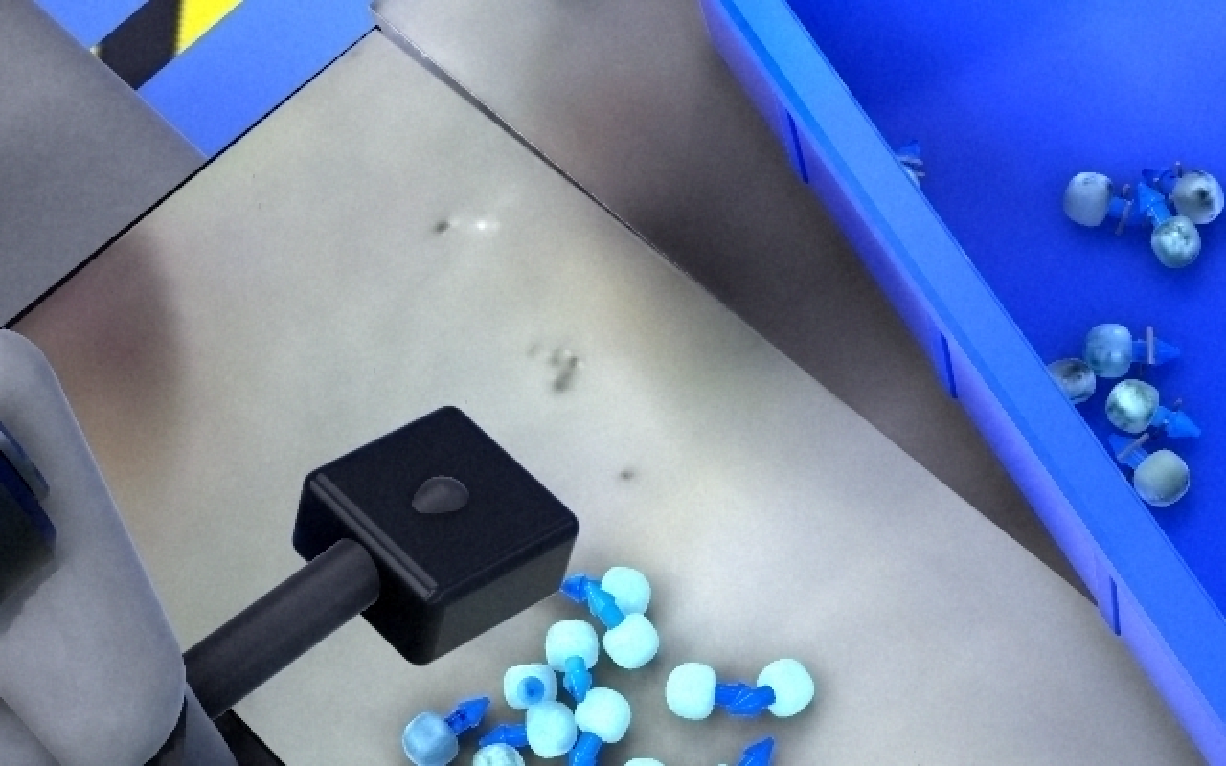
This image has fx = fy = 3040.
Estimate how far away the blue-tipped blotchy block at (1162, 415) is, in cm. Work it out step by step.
Physical size ≈ 2.3 cm
Edge pixels: (1109, 398), (1197, 427)
Apparent size = √((1197 − 1109)² + (427 − 398)²) = 93 px
Distance = focal length × physical size ÷ apparent size = 3040 × 2.3 ÷ 93 = 75.2 cm
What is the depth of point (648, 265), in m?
0.793
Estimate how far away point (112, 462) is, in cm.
78.6
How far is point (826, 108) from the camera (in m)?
0.691
